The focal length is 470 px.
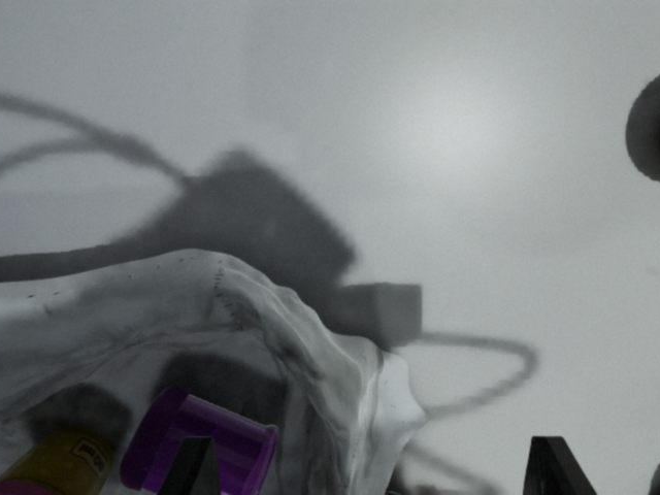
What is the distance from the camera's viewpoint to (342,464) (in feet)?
0.562

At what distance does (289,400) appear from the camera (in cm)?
23.6

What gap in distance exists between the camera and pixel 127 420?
0.242 meters

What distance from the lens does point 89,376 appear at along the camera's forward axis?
20.9 centimetres

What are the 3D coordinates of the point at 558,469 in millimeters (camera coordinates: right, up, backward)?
(51, -49, -102)

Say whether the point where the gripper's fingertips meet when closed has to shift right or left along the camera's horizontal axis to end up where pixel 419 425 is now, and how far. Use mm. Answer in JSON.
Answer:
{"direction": "right", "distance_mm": 35}

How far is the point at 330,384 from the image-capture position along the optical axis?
17.1cm

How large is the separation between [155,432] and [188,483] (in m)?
0.112

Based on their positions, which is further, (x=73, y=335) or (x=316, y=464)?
(x=316, y=464)

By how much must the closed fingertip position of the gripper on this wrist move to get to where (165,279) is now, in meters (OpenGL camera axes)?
(-0.071, 0.040, -0.044)

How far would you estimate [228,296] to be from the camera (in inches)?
6.47

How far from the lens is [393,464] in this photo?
235 millimetres

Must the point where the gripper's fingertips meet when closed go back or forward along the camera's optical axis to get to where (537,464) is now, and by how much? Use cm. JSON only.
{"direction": "back", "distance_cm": 1.9}

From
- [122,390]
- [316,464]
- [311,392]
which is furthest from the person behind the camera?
[122,390]

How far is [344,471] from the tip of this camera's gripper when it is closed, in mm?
53

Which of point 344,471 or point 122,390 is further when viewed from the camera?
point 122,390

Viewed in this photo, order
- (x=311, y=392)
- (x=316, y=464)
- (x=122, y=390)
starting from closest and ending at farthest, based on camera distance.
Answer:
(x=311, y=392) → (x=316, y=464) → (x=122, y=390)

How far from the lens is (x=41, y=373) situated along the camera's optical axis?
169mm

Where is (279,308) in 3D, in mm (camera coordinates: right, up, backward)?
(-18, -23, -174)

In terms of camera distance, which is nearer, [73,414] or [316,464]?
[316,464]

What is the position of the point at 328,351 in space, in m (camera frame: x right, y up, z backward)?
(0.000, -0.040, -0.181)

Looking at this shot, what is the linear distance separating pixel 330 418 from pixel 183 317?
0.062 m

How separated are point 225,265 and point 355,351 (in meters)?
0.070

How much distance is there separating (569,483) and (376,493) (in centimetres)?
14.3

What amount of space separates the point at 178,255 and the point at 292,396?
3.85 inches

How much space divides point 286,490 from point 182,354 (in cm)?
8.4

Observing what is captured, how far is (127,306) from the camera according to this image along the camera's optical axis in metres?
0.170
